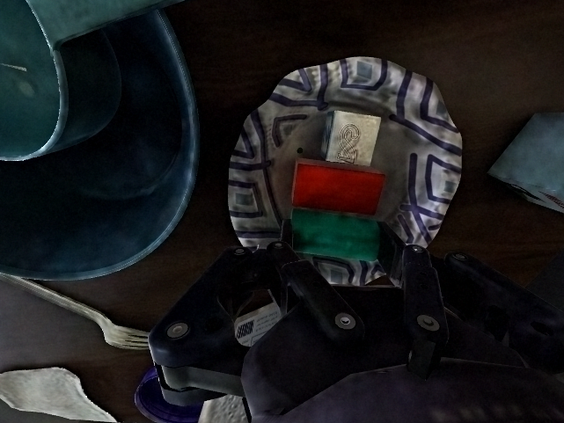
<question>From the wrist camera's point of view, how high or low is the fork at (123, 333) relative to the gripper's aim? Measure in inches.</question>
<answer>4 down</answer>
<question>I want to touch the white napkin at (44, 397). How should I move, in my own frame? Measure in inches.</question>
<answer>12 left, 8 down and 1 forward</answer>
<question>distance left right from fingers to the fork? Measure in inches.</question>
<answer>7 left</answer>
<question>Looking at this photo, what's the depth of the fork? Measure in inches.</question>
<answer>9</answer>
